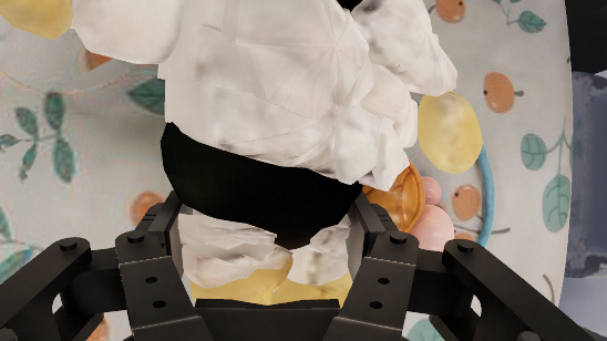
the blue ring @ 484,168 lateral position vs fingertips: right 13 cm
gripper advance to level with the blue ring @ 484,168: 7 cm
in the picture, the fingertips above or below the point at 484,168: below
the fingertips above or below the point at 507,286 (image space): above
